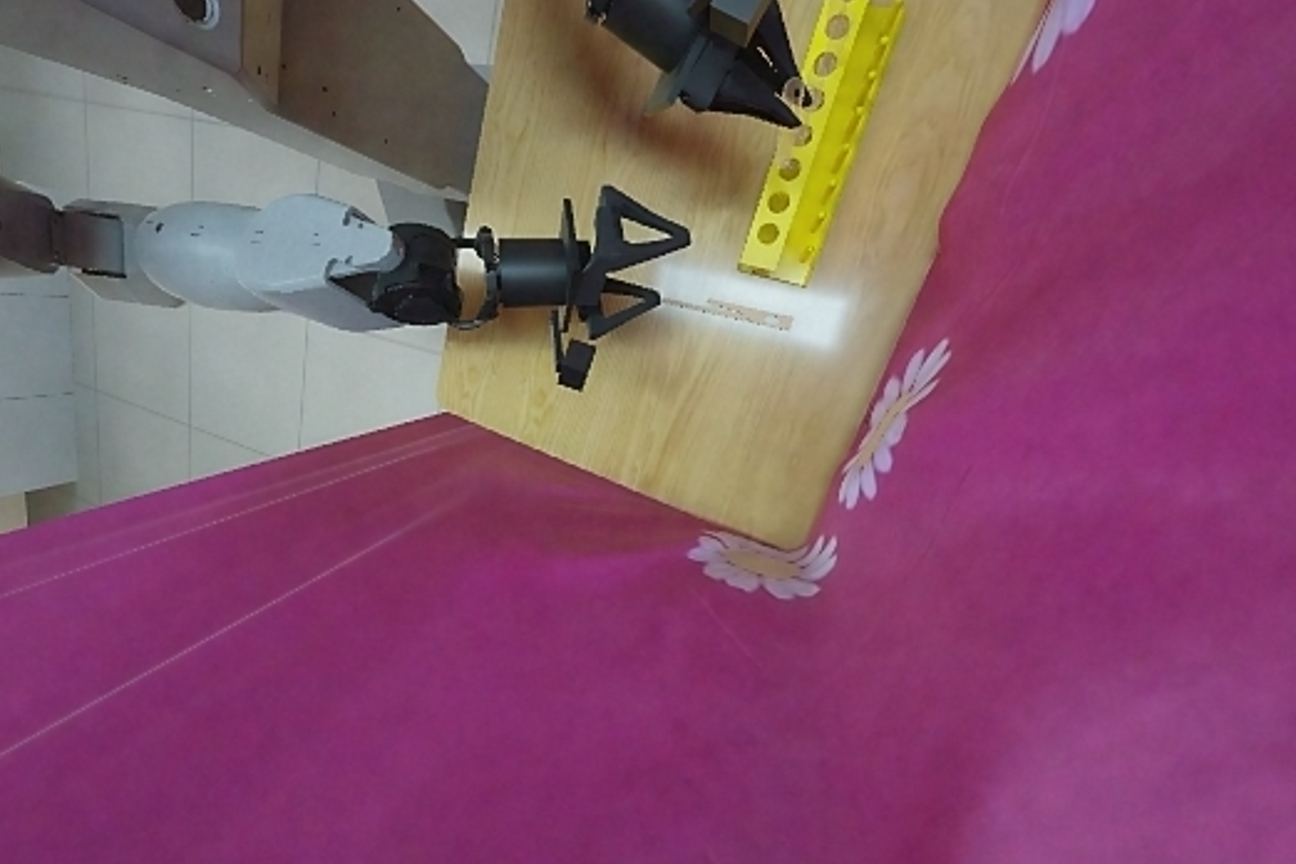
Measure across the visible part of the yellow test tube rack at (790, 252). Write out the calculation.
Actual span ≈ 31.6 cm
Opposite edges: (769, 277), (869, 5)
Apparent span = sqrt((869 - 769)^2 + (277 - 5)^2) = 290 px
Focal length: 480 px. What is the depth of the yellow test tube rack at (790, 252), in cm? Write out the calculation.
Depth = focal length * actual span / apparent span = 480 * 31.6 / 290 = 52.3 cm
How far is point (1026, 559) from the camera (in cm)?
22.9
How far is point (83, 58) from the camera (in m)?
0.399
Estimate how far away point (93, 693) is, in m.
0.271
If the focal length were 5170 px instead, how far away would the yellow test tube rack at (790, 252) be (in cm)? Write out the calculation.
Depth = focal length * actual span / apparent span = 5170 * 31.6 / 290 = 563.4 cm
